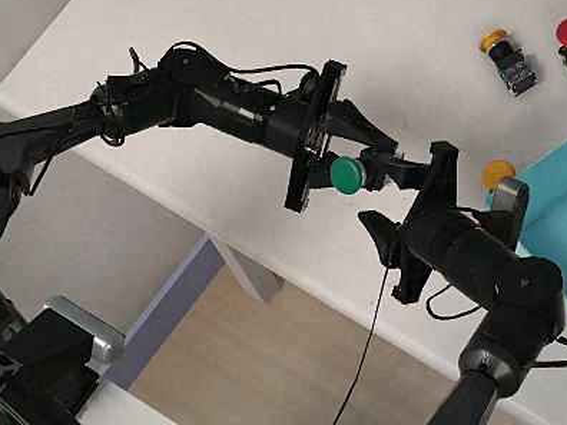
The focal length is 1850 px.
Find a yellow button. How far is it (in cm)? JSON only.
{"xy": [523, 79], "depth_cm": 213.0}
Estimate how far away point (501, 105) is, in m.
2.151
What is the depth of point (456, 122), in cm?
215.5
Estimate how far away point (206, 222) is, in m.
2.174
